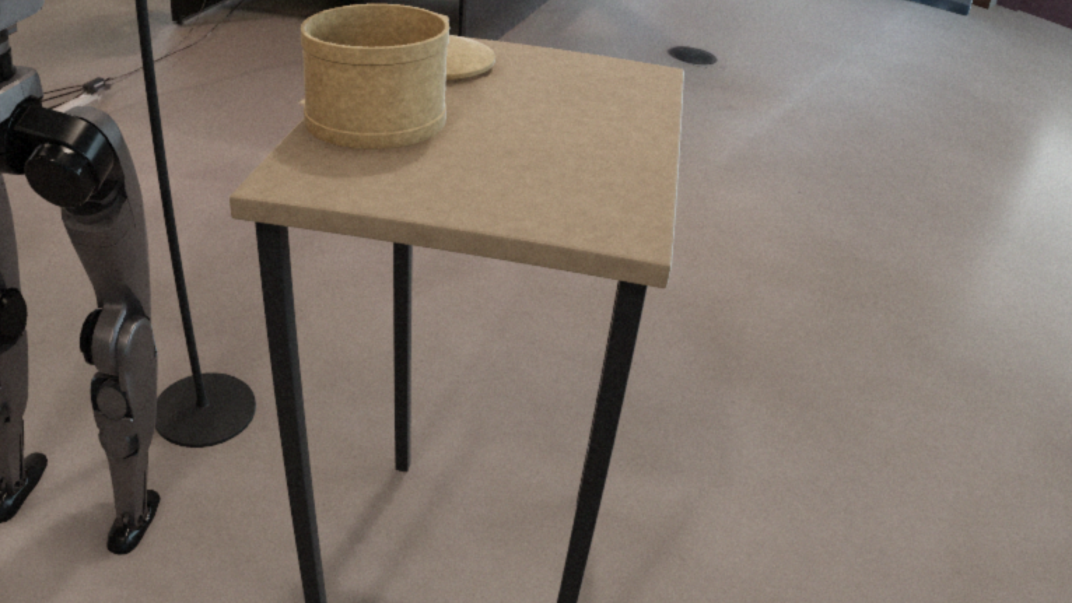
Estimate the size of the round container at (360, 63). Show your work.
Real size ≈ 12.4 cm
Edge pixels: (303, 76), (445, 76)
Size in pixels = 445 − 303 = 142 px
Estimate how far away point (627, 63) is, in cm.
95.8
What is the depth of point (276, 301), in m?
0.759
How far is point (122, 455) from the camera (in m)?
1.223
